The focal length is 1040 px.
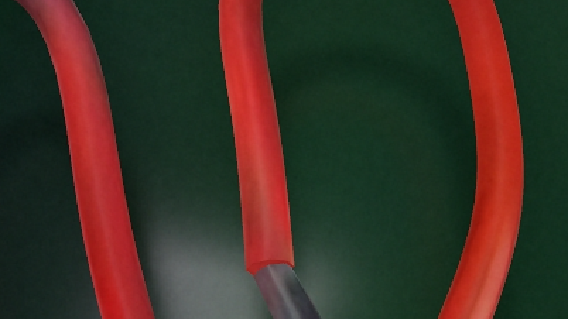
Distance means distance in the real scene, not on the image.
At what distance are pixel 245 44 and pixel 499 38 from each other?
33mm

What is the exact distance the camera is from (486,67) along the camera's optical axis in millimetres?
135

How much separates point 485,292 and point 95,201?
47 millimetres

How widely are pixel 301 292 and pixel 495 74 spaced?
0.04 m

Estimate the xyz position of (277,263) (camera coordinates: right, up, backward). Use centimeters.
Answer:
(-0.1, -1.2, -12.3)

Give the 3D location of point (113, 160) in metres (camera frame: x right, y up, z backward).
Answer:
(-0.021, 0.000, -0.128)

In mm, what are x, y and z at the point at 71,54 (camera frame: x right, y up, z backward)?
(-27, 13, -133)

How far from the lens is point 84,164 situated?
12.6 cm

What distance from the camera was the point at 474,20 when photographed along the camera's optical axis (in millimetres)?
138

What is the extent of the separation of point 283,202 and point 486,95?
1.18 inches

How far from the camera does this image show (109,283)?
11.9 cm

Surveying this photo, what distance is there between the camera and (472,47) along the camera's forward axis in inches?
5.39

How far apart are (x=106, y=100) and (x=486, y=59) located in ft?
0.16

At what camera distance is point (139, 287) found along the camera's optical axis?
120 millimetres

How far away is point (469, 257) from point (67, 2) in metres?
0.06

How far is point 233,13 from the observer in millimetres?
138

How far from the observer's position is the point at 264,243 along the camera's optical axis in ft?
0.40

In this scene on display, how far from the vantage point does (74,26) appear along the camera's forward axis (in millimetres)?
135

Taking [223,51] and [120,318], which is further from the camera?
[223,51]
